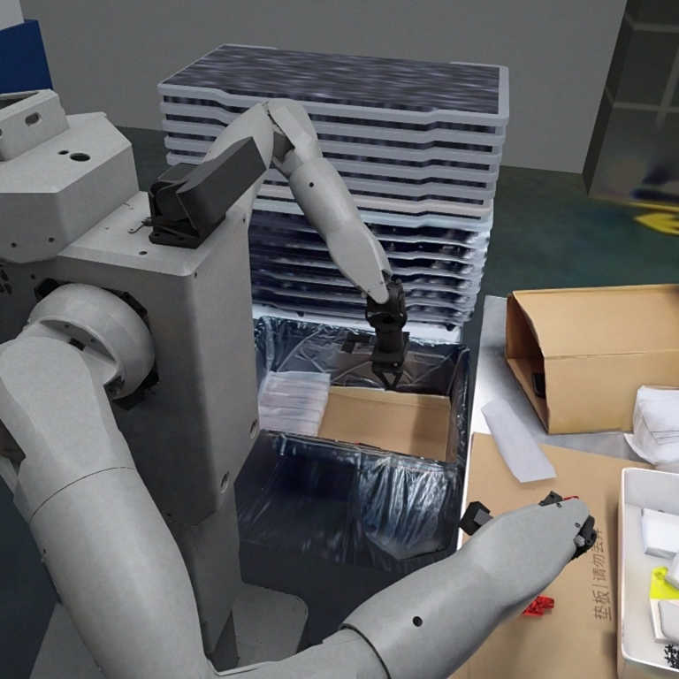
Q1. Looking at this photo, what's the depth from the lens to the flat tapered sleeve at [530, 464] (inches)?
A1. Estimated at 48 in.

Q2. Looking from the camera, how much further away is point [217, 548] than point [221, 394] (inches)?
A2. Roughly 11 in farther from the camera.

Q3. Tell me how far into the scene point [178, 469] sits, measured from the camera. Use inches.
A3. Somewhere near 37 in.

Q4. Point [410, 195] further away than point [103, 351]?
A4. yep

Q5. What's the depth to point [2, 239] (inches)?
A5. It's roughly 29 in from the lens.

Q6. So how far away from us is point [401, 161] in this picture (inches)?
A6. Point [401, 161] sits about 60 in away.

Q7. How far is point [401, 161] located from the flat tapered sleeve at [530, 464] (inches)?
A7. I get 30 in.

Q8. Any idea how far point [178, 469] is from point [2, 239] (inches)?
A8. Straight line: 16 in.

